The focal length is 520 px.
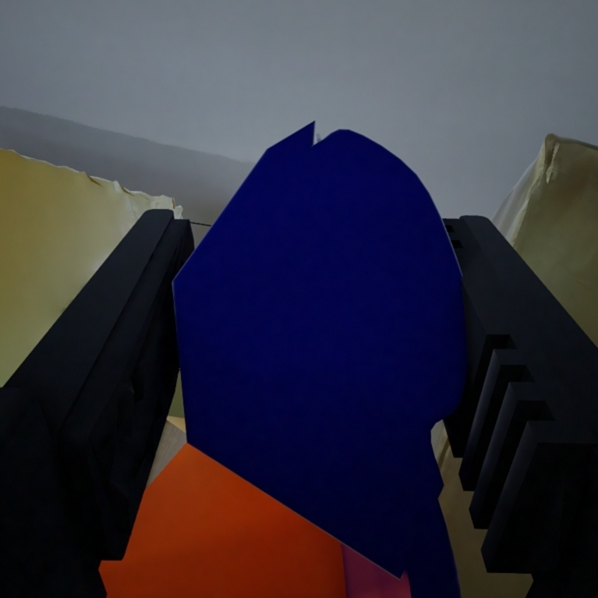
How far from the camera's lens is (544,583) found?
0.04 metres

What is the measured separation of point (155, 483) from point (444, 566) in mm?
82

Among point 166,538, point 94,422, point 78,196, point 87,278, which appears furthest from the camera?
point 78,196

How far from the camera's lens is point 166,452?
0.41 metres

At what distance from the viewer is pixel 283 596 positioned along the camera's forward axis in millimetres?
103

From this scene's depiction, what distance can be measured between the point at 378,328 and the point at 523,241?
0.441 ft

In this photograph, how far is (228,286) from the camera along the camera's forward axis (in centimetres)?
5.2

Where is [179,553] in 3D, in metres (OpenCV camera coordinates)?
(-0.024, 0.052, 0.105)

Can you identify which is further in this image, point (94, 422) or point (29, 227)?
point (29, 227)

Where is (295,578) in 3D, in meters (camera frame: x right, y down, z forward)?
(-0.001, 0.056, 0.104)

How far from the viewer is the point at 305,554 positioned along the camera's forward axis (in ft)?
0.35

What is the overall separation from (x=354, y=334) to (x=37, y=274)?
0.711 ft

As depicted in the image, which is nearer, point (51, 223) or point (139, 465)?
point (139, 465)

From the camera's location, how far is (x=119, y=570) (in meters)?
0.10

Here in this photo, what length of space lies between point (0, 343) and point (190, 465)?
14.1 centimetres

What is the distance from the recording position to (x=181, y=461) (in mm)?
112

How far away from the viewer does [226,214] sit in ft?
0.18

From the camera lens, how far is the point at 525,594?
0.12 metres

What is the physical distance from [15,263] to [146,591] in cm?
17.7

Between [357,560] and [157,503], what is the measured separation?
0.04 meters

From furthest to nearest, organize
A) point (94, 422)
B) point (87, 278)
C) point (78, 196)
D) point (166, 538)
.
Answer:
point (78, 196)
point (87, 278)
point (166, 538)
point (94, 422)

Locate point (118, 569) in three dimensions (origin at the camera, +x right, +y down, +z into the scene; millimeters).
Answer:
(-36, 54, 104)

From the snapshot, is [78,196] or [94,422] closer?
[94,422]
